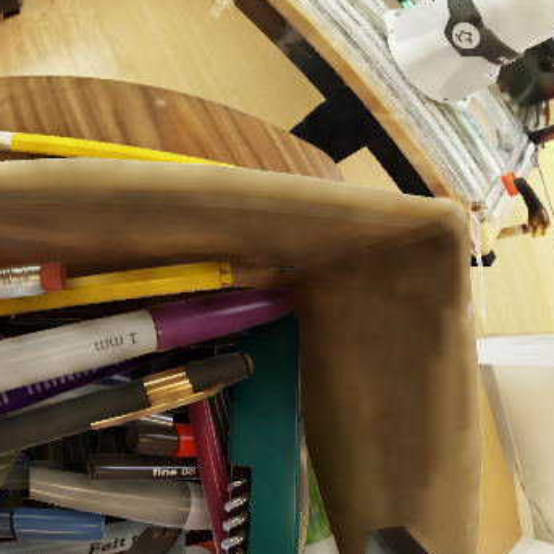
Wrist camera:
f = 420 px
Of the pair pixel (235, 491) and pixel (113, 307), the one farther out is pixel (113, 307).
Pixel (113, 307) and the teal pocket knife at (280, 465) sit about 0.083m from each other.
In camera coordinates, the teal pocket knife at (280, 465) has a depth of 0.108m.
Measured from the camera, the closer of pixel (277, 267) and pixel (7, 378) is pixel (7, 378).
